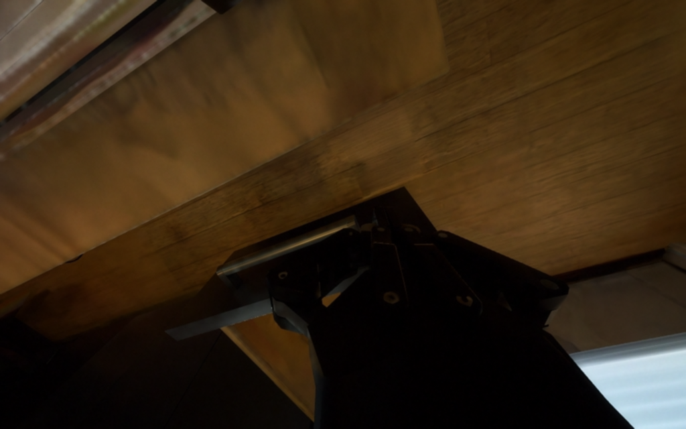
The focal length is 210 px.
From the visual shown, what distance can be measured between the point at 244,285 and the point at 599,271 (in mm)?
1605

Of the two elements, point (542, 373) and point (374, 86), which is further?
point (374, 86)

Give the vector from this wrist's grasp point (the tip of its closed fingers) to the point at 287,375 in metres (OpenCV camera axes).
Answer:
(-0.121, 0.255, 0.163)

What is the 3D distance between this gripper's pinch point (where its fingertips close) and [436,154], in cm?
78.1

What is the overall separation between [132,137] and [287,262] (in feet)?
0.376

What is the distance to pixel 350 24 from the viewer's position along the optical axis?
9.3 centimetres

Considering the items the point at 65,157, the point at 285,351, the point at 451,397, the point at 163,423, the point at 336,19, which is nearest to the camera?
the point at 451,397

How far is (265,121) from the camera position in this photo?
112 mm

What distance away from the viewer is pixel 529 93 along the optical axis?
0.734 metres

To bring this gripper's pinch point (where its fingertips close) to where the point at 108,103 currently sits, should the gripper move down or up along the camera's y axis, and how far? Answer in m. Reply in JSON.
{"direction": "up", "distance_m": 0.061}

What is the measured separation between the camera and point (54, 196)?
0.135 meters

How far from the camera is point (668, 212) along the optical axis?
903 mm

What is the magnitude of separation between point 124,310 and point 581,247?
254.3 cm

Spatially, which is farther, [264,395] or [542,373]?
[264,395]

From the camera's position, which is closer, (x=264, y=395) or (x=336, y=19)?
(x=336, y=19)

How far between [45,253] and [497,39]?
1.068 metres

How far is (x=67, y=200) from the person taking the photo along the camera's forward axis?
0.136 m

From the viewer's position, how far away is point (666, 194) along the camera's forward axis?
2.854 feet

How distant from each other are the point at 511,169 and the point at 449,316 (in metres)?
1.032

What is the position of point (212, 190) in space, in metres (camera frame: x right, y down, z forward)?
(-0.585, -0.106, 0.932)

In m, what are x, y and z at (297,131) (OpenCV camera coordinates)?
(-0.025, -0.045, 0.114)

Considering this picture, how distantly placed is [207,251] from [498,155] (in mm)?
1404

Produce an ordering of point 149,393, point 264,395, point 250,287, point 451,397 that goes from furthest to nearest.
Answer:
point 149,393 → point 264,395 → point 250,287 → point 451,397

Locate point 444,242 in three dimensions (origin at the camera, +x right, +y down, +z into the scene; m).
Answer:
(0.056, 0.016, 0.116)

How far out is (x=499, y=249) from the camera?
1012mm

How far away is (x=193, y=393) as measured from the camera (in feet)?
1.871

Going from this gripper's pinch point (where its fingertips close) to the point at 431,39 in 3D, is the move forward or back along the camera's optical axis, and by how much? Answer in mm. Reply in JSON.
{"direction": "back", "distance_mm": 78}
